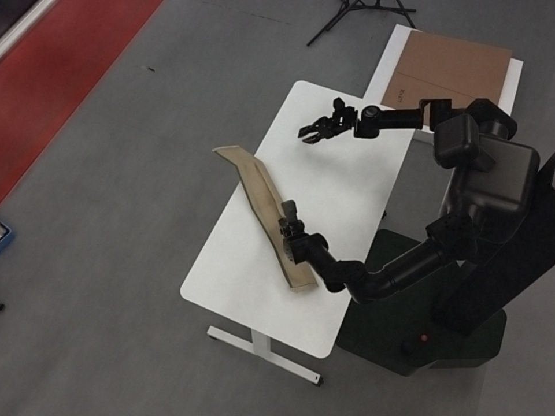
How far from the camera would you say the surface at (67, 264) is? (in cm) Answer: The z-distance from the camera to the surface at (67, 264) is 281 cm.
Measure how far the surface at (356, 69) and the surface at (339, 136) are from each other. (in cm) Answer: The straight-line distance between the surface at (356, 69) and the surface at (339, 136) is 146 cm.
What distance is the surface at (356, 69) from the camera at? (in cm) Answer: The surface at (356, 69) has a depth from the camera of 353 cm.
